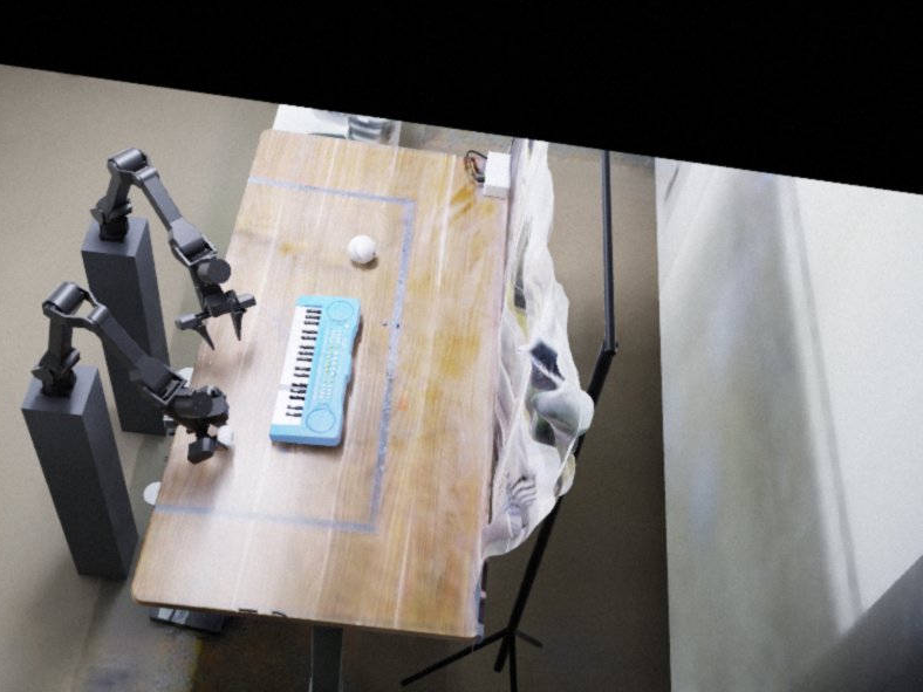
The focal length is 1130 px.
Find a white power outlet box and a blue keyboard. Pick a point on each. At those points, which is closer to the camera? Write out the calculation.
White power outlet box: at (501, 170), depth ≈ 323.9 cm
Blue keyboard: at (329, 335), depth ≈ 279.3 cm
Compare the depths: 279.3 < 323.9
Closer to the camera: blue keyboard
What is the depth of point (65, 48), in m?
1.061
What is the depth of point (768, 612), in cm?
261.2
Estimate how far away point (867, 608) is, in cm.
211.8
